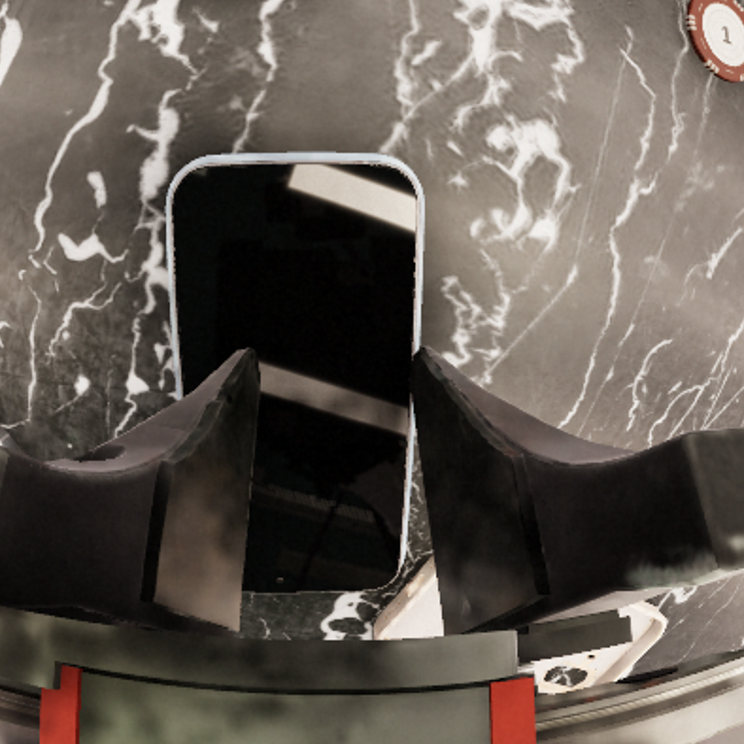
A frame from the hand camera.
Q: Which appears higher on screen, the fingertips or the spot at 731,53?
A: The spot at 731,53.
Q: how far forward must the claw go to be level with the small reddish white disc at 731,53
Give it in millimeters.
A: 93 millimeters.
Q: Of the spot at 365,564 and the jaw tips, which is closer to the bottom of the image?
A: The spot at 365,564.
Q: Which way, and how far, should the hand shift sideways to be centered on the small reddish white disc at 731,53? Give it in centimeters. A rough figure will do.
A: Right: 16 centimeters.
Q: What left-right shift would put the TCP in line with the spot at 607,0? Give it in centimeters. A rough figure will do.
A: Right: 10 centimeters.
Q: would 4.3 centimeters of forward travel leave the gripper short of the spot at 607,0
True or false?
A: True.
